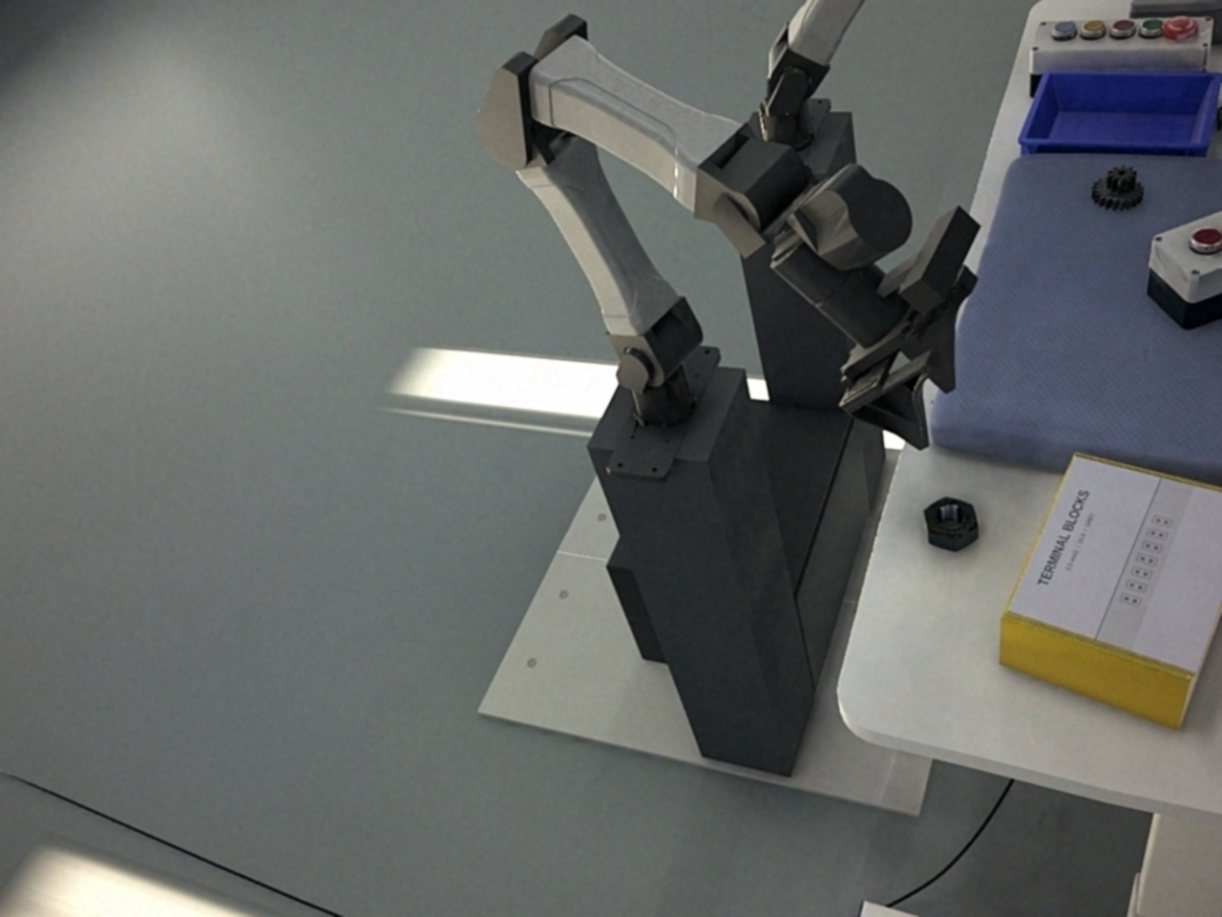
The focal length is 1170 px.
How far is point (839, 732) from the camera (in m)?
1.76
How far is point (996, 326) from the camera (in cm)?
119.6
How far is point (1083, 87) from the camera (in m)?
1.44
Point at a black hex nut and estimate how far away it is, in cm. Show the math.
Pixel: (961, 507)
Opposite edges: (945, 496), (956, 552)
Size in the image = sqrt((956 - 945)^2 + (552 - 496)^2) = 57 px
Real size ≈ 5.5 cm
Depth = focal length * real size / size in the image = 1170 * 5.5 / 57 = 112.9 cm
